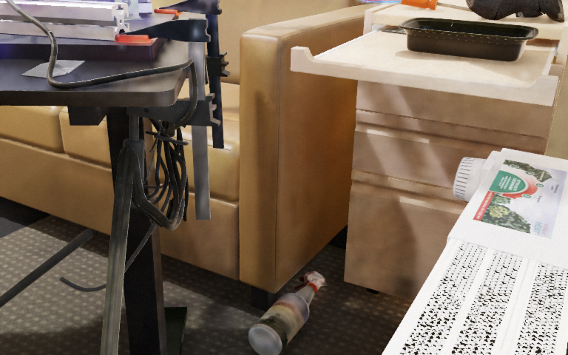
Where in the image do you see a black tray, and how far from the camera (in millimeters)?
[495,41], 898 millimeters

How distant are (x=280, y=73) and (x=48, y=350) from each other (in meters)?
0.82

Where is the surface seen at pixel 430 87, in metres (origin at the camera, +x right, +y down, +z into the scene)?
(0.210, -0.128, 0.806)

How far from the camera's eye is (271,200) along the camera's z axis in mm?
1224

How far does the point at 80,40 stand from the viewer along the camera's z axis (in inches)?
26.50

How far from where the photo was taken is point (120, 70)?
2.012ft

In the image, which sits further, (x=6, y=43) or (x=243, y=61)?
(x=243, y=61)

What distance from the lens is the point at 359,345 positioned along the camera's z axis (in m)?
1.33

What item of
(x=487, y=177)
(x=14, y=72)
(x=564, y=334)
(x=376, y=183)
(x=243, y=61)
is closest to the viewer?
(x=564, y=334)

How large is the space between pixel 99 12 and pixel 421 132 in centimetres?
74.7

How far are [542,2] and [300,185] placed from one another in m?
0.62

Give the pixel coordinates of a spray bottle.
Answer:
[275, 323]

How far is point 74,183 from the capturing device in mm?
1558

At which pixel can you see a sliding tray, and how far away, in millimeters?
(381, 55), 942 millimeters

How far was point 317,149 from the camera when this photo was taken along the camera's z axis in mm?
1344

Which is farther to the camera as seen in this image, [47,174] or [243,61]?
[47,174]

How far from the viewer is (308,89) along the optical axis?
1232 mm

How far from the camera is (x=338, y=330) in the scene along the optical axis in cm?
137.9

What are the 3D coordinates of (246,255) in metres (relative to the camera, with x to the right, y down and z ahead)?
(-0.087, 0.182, 1.318)

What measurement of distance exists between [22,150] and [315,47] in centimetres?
94.1
